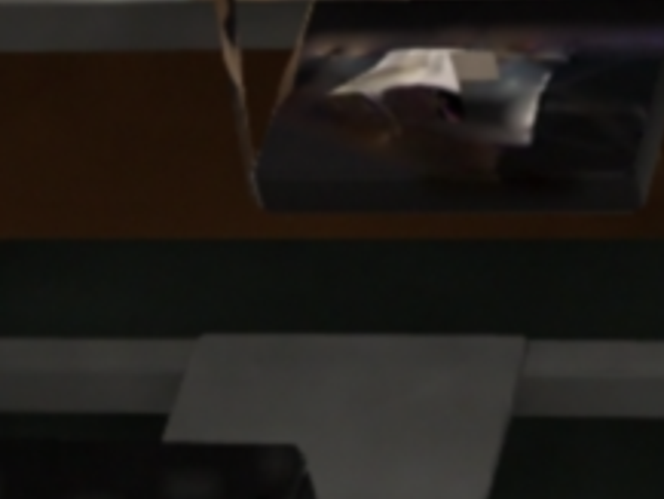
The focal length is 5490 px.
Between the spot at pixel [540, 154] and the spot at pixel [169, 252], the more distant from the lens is the spot at pixel [169, 252].
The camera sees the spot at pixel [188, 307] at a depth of 15 ft.
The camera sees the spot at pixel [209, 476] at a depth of 14 ft.
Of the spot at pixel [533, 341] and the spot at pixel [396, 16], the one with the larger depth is the spot at pixel [533, 341].
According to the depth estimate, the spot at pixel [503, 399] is 14 ft from the camera.
